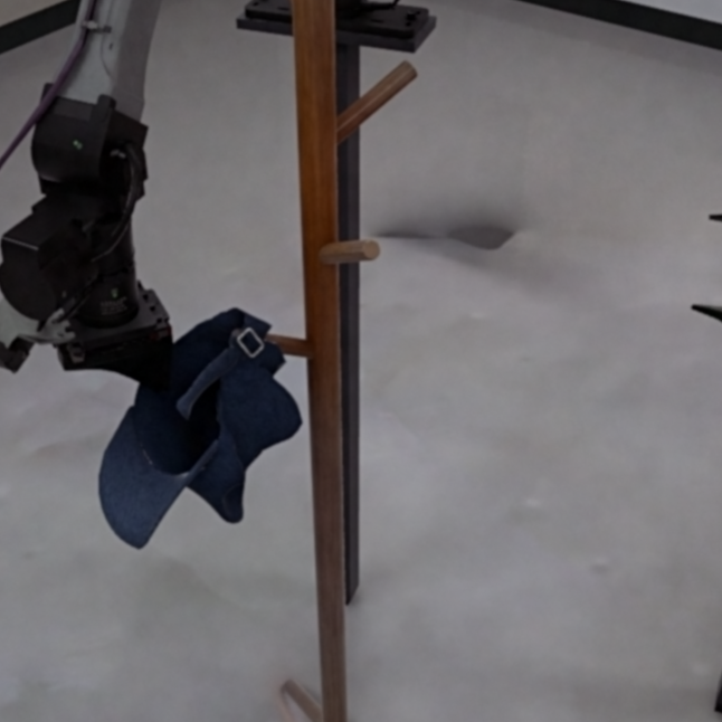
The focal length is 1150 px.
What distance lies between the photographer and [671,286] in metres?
2.611

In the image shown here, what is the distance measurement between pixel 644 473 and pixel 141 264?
1249 mm

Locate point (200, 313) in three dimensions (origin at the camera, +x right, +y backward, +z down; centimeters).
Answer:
(-35.2, -252.3, -10.4)

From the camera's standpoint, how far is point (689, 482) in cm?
210.8

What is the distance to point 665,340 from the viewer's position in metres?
2.451

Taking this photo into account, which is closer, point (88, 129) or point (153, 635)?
point (88, 129)

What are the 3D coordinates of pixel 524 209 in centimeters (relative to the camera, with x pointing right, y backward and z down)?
(40.7, -288.0, -37.6)

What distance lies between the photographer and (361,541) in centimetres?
198.6

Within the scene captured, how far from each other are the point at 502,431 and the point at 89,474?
783mm

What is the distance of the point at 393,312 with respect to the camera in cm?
252.9

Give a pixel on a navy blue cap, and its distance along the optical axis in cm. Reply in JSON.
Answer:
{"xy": [247, 411], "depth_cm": 101.5}

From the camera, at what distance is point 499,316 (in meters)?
2.517

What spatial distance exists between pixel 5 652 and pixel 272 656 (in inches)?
16.61

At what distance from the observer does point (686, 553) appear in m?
1.968

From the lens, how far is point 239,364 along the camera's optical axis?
99.7cm

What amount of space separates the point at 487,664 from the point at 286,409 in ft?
2.949

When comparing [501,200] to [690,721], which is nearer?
[690,721]

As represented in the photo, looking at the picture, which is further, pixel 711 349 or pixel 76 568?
pixel 711 349
